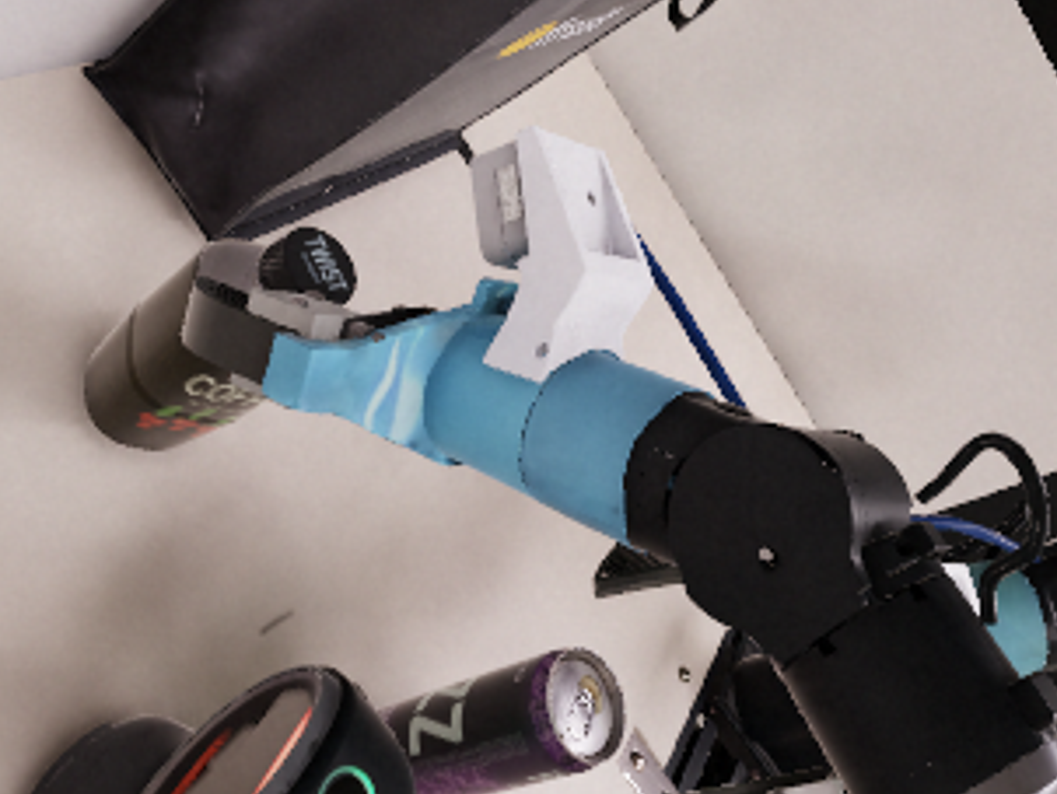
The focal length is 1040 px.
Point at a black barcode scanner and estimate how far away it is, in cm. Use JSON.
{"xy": [292, 785], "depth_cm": 36.4}
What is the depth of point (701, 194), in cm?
114.3
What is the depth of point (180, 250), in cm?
60.2
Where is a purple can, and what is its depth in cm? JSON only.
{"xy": [435, 729], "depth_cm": 50.4}
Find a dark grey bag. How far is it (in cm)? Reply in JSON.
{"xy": [253, 120], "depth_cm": 59.3}
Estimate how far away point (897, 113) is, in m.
1.031
